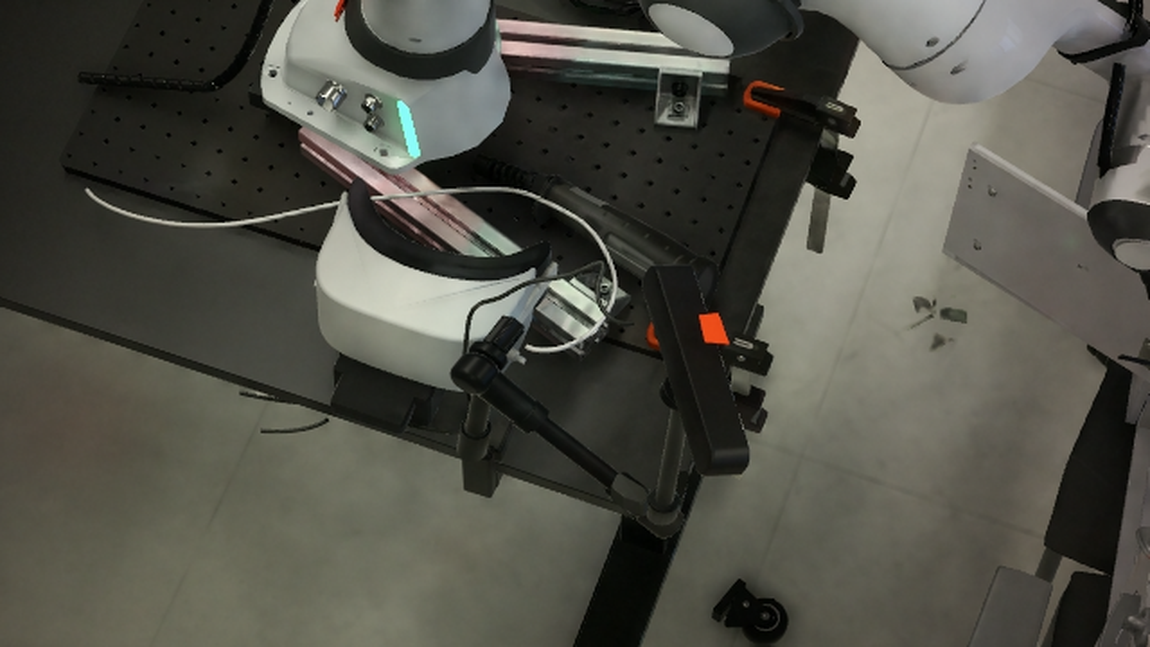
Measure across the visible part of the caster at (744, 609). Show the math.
Actual span ≈ 8.0 cm
Edge pixels: (722, 596), (784, 633)
Span in the image = sqrt((784 - 722)^2 + (633 - 596)^2) = 72 px
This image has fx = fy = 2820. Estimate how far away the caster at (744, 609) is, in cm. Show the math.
Distance from the camera = focal length * actual span / span in the image = 2820 * 8.0 / 72 = 313.3 cm
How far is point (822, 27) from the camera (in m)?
2.65
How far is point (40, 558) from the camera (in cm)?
318.4
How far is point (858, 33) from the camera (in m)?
2.02
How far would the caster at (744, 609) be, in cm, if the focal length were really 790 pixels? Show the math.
Distance from the camera = focal length * actual span / span in the image = 790 * 8.0 / 72 = 87.8 cm
